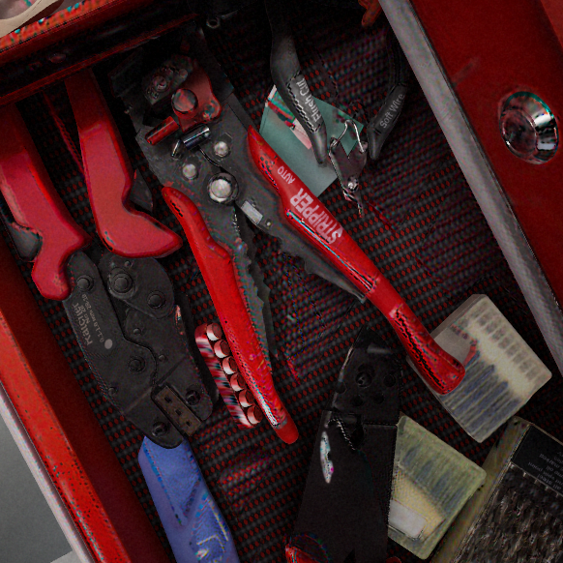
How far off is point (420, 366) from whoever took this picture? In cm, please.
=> 22.0 centimetres.
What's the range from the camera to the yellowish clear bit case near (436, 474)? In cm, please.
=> 23.1 centimetres.
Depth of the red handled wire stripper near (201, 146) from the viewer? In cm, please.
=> 21.7 centimetres.
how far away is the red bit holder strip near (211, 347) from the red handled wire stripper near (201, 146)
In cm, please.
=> 8.9 centimetres.
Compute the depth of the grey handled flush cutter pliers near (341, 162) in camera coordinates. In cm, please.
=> 23.1 centimetres.
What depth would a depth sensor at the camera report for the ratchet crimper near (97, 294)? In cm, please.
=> 21.6 centimetres.
